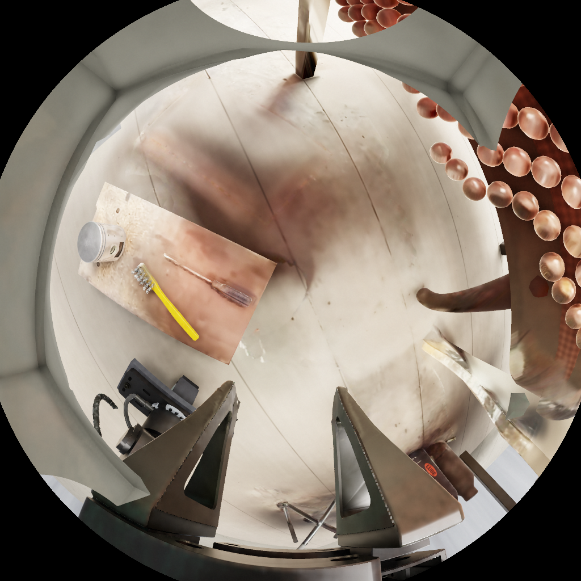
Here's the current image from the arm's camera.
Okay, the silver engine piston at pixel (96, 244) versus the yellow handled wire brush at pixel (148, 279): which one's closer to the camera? Depth-wise, of the silver engine piston at pixel (96, 244) and the yellow handled wire brush at pixel (148, 279), the nearer is the silver engine piston.
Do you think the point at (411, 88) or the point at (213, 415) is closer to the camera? Weighing the point at (411, 88) against the point at (213, 415) for camera distance, the nearer is the point at (213, 415).
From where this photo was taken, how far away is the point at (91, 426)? From the viewpoint of this photo, the point at (91, 426) is 0.008 metres away.
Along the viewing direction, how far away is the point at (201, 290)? Measured from the camera, the point at (201, 290) is 0.267 metres away.
